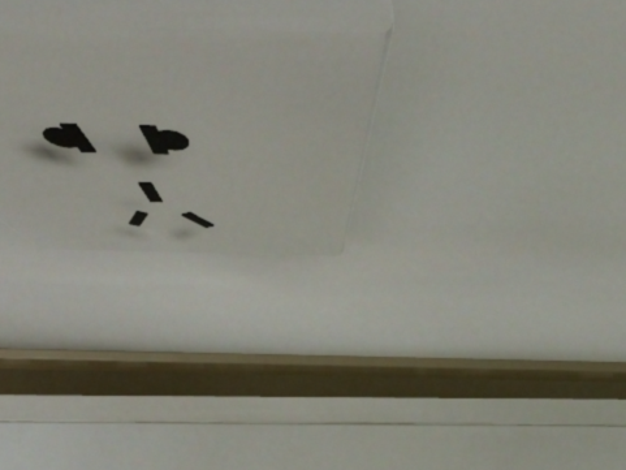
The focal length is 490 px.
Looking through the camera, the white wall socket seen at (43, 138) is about 3.2 inches away.
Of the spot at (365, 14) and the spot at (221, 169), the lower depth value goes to the spot at (365, 14).
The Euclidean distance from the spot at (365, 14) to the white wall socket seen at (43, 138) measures 2.3 inches.
